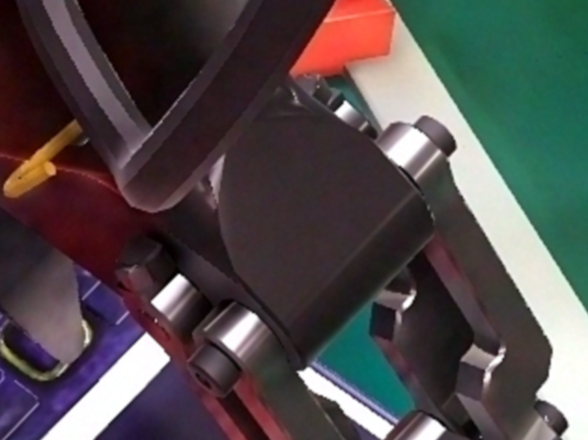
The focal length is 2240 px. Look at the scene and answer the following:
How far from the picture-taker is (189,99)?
17.0 centimetres

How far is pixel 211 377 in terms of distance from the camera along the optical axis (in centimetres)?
25.8

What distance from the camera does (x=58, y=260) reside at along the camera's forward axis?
1.230 ft

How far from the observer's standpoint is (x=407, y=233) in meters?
0.26

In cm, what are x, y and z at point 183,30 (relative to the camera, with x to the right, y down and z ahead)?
(-1.2, -2.1, 24.5)

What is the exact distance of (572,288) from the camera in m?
0.79

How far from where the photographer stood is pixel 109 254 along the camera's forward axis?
0.29 m

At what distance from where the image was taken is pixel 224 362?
10.18 inches

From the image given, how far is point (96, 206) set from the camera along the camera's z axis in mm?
274

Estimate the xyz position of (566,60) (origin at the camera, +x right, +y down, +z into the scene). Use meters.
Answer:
(0.110, -0.064, 0.906)

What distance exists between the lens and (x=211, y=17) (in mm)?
249
